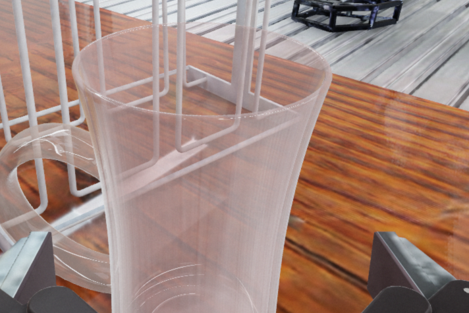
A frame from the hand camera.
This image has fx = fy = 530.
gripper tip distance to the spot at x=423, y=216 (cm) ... 19.6
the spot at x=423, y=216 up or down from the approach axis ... down
